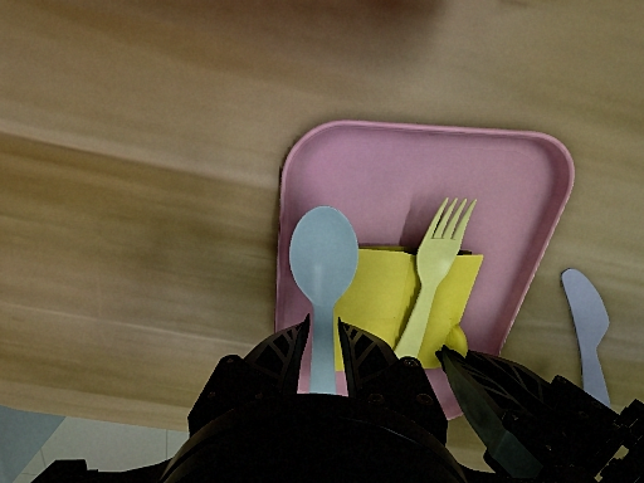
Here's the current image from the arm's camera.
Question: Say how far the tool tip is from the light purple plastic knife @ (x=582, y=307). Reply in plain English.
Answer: Around 20 cm to the light purple plastic knife.

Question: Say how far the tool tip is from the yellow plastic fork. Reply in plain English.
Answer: Around 8 cm to the yellow plastic fork.

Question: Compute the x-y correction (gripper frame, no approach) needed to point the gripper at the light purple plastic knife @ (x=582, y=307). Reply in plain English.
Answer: Move the gripper 20 cm right and 2 cm down.

